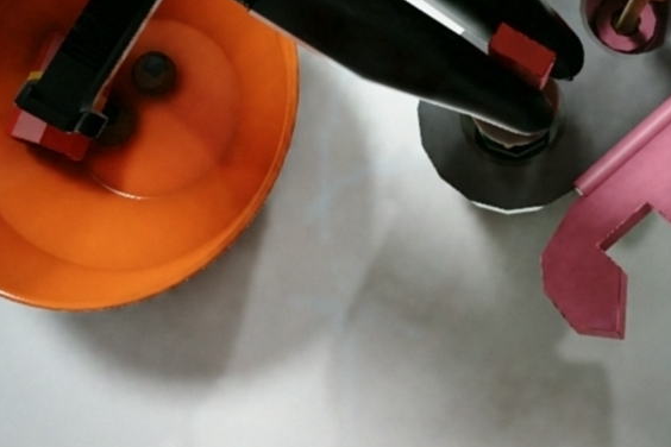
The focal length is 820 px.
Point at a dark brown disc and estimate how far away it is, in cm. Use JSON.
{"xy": [151, 64], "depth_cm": 33.9}
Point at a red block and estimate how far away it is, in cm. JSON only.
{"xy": [512, 42], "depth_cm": 15.2}
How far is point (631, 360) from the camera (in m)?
0.320
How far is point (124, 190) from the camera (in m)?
0.341
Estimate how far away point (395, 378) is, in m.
0.328
